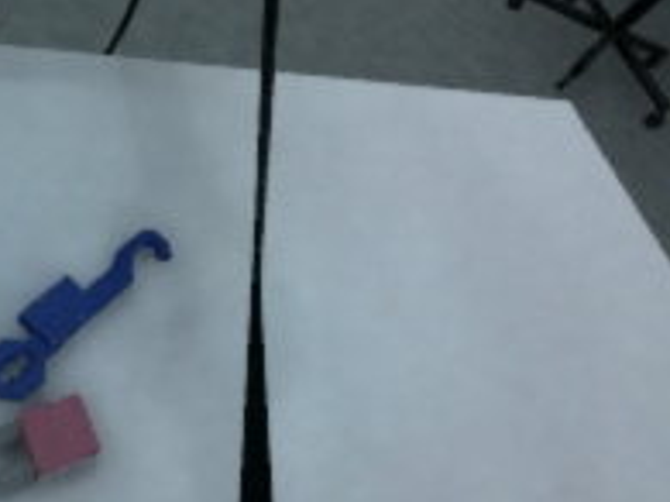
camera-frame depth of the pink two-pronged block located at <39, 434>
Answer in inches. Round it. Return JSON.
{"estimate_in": 12}
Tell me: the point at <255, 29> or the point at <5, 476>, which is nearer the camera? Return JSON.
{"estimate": "point at <5, 476>"}
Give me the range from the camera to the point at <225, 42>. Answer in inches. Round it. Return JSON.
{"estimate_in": 67}
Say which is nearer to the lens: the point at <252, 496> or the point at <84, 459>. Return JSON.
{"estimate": "point at <252, 496>"}
